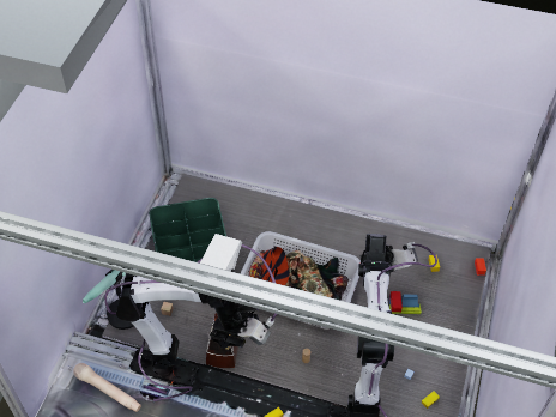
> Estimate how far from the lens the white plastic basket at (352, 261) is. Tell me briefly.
The white plastic basket at (352, 261) appears at a camera distance of 2.66 m.
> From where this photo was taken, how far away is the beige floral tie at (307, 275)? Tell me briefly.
From the viewpoint of this photo, the beige floral tie at (307, 275) is 2.67 m away.
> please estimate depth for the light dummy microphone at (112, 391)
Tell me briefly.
The camera is separated from the light dummy microphone at (112, 391) by 2.43 m.
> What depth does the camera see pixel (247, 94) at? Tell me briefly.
From where the picture was taken, pixel (247, 94) is about 2.66 m away.
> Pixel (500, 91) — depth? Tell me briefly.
The distance from the camera to pixel (500, 91) is 2.36 m.
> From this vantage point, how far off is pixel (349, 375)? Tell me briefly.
From the viewpoint of this photo, pixel (349, 375) is 2.51 m away.
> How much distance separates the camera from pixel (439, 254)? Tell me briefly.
The z-distance from the camera to pixel (439, 254) is 2.79 m.
